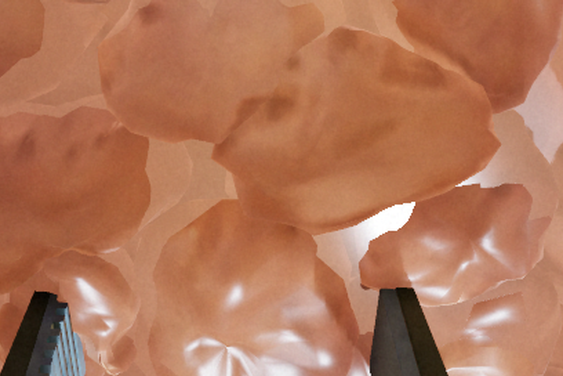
Query: Robot, how far forward along the tool axis is the spot at pixel (x=420, y=3) from your fingertips in centimeters?
Result: 0.6 cm.
Query: Please say if the spot at pixel (x=2, y=75) is on the left or right of the tool.
Result: Left.
Query: Given the gripper's current pointing direction, how far ahead of the fingertips is the spot at pixel (x=2, y=75) in centimeters?
Result: 0.6 cm.
Query: Should the hand be moved left or right to match up with the spot at pixel (x=420, y=3)?
Result: Right.
